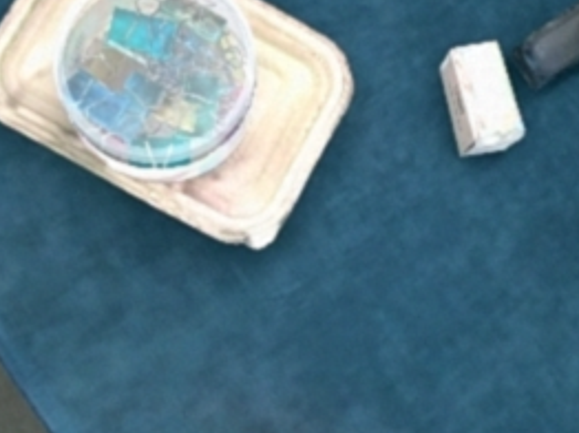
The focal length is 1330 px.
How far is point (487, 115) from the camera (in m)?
0.77
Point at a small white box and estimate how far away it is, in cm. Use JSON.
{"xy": [491, 120], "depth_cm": 77.3}
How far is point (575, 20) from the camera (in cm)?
79.2
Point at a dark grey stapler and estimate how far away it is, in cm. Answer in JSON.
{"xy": [564, 32], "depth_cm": 79.1}
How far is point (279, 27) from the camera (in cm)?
73.3
